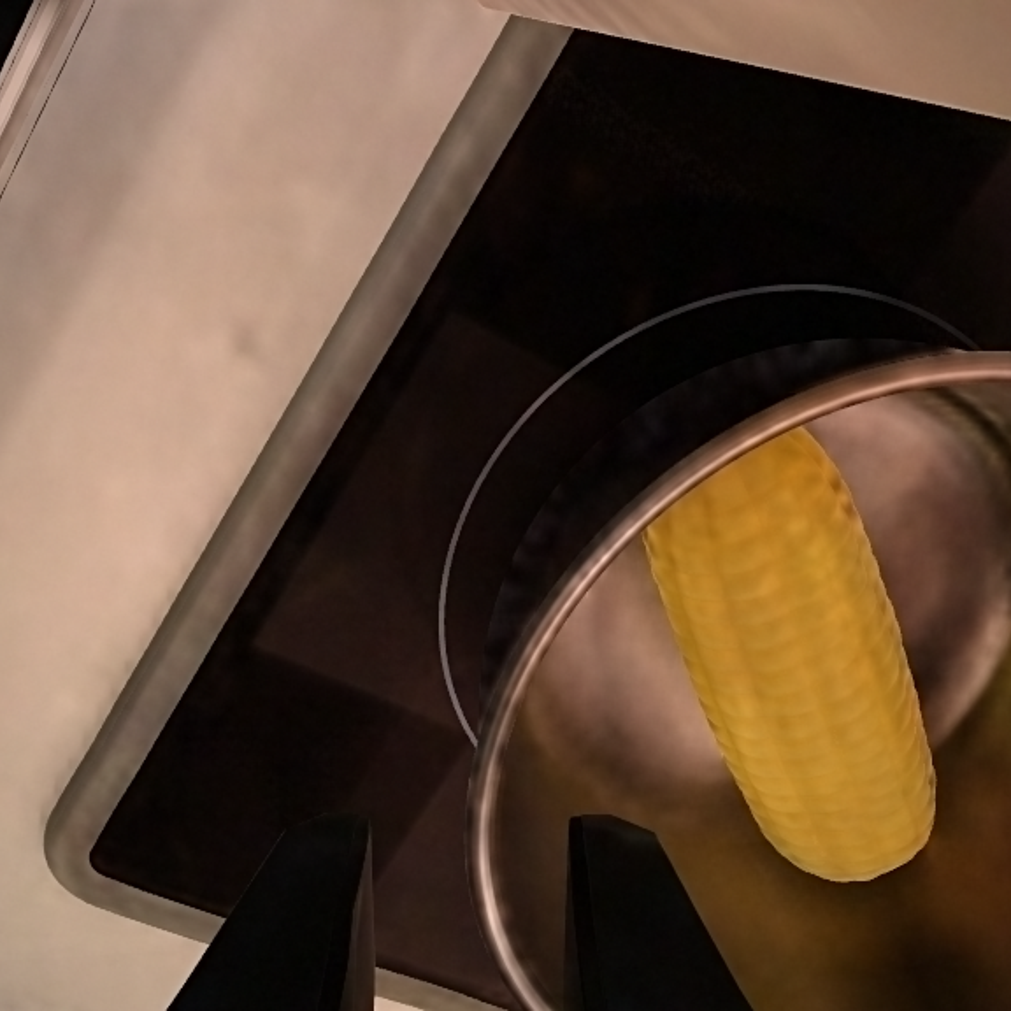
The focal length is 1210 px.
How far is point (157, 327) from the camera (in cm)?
17.2
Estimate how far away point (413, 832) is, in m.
0.212
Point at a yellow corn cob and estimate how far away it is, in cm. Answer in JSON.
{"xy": [778, 515], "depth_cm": 16.1}
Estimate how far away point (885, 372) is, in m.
0.135
